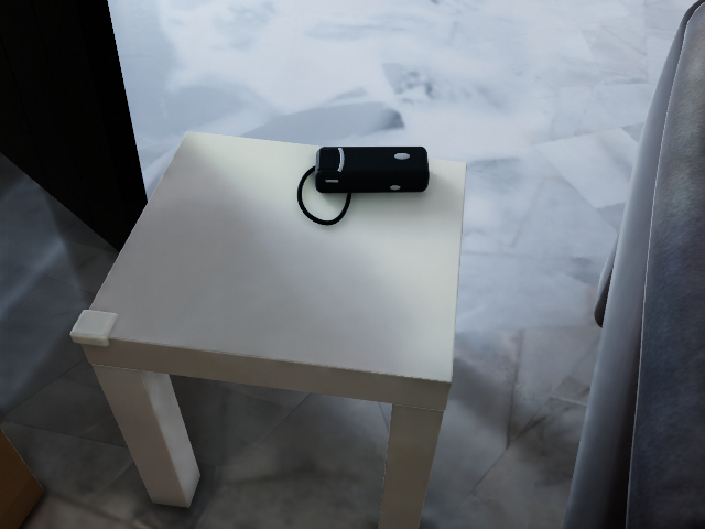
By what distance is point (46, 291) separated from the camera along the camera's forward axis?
3.777 ft

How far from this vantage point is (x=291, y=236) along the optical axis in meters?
0.747

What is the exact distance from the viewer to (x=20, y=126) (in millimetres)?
1226

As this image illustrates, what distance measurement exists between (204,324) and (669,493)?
1.437 ft

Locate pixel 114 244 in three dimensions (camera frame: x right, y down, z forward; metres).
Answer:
(-0.399, -0.034, 1.203)

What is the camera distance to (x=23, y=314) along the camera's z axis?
1.117 metres

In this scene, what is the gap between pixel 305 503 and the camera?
916 mm

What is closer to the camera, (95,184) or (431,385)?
(431,385)

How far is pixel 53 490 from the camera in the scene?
3.012 ft

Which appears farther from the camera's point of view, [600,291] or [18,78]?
[18,78]

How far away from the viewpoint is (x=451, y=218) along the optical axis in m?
0.773

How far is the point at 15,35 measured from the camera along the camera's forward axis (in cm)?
104.0

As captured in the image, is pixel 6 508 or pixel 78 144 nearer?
pixel 6 508

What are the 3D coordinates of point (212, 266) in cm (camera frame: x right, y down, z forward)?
(-14.0, 0.2, 71.5)

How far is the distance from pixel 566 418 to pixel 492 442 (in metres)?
0.117

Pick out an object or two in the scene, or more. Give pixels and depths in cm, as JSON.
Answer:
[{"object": "white side table", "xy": [375, 311], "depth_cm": 68.0}, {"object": "black portable speaker", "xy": [339, 170], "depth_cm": 77.6}]

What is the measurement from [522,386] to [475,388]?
7.0cm

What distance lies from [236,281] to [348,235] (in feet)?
0.423
